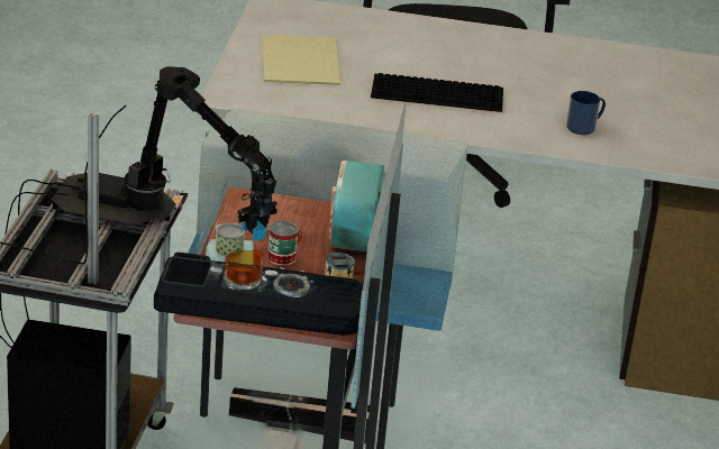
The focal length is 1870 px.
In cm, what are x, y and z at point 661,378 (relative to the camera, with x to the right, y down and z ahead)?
(84.6, 43.3, 523.1)

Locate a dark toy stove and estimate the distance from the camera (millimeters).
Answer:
(190,285), 4217 millimeters

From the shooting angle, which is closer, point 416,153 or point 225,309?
point 225,309

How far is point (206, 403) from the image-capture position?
4.976 meters

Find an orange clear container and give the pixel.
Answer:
(238, 272)

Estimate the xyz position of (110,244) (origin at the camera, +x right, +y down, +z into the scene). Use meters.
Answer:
(-0.587, 0.046, 4.404)

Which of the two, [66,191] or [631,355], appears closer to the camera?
[66,191]

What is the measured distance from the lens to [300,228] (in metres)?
4.543

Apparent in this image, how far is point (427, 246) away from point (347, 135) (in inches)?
13.80

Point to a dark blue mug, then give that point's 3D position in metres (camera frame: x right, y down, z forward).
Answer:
(578, 118), at (0.582, -0.283, 4.968)

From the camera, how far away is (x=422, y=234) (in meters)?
4.760

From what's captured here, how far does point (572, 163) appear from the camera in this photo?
16.027 ft

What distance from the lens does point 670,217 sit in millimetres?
4962

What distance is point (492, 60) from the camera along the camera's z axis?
17.517 feet

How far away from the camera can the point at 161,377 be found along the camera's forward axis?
15.906 feet

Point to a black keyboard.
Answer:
(487, 101)

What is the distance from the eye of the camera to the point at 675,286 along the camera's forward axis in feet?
16.633

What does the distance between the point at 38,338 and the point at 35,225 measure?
0.270 meters

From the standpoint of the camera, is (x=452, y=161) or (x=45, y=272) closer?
(x=45, y=272)

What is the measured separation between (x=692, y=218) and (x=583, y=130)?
371mm

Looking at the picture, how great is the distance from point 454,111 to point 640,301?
2.399 ft
